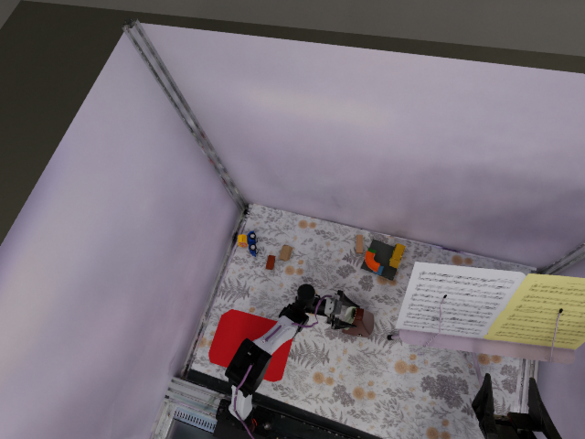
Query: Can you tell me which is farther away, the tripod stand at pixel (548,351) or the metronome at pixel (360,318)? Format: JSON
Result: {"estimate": "metronome"}
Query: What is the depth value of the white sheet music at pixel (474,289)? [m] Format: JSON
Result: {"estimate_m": 0.84}
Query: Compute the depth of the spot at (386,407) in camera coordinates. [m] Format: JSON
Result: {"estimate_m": 1.38}
